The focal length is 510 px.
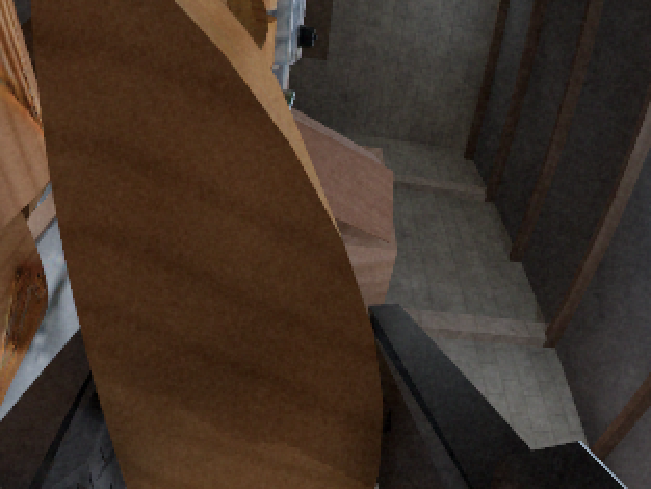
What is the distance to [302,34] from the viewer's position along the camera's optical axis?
3.519ft

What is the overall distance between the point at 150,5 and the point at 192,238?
17 mm

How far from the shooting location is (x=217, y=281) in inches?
1.54

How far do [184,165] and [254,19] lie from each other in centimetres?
25.6

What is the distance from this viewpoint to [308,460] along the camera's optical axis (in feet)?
0.164

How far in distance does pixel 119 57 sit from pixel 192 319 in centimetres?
2.1

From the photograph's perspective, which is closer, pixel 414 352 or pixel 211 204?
pixel 211 204

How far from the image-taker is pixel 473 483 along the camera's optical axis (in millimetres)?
35

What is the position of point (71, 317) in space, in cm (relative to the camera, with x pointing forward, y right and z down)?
(28.5, -15.7, 4.5)

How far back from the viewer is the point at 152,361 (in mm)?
42

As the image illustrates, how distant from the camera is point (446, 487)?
0.115ft

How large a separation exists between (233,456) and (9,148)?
0.403 feet

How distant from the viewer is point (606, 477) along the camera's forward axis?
2.8cm

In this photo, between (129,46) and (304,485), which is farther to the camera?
(304,485)

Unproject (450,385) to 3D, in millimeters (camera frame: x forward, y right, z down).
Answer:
(49, 13, 14)

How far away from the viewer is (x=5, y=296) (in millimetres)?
162
